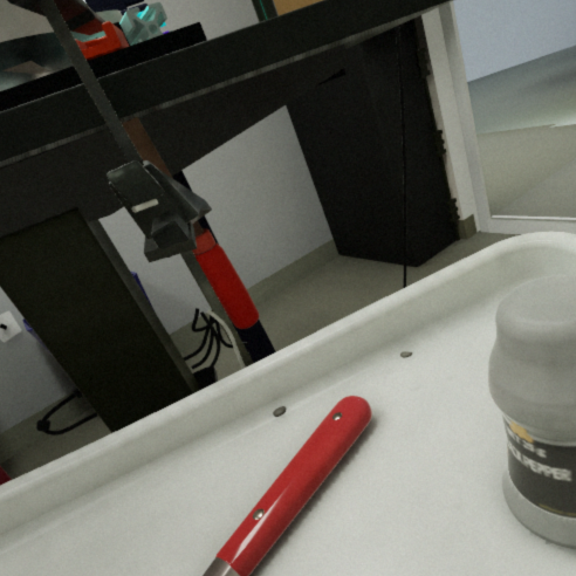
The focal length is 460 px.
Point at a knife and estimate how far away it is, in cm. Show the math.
Position in the image: (290, 500)
Edge pixels: (236, 528), (266, 552)
Size in the image = √((266 − 236)² + (552 − 528)²) = 38 px
True size ≈ 1.4 cm
Depth = focal length × true size / size in the image = 460 × 1.4 / 38 = 16.9 cm
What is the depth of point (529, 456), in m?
0.125
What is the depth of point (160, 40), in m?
0.246
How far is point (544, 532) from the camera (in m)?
0.133
